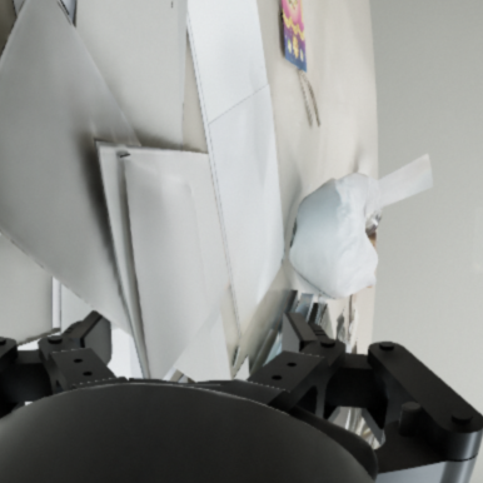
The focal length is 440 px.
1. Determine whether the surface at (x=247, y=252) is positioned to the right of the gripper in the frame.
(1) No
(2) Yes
2
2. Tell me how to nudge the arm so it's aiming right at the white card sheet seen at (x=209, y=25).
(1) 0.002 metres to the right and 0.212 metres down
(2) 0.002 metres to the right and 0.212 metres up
2
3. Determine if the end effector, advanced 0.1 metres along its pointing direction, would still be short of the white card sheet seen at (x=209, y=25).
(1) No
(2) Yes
2
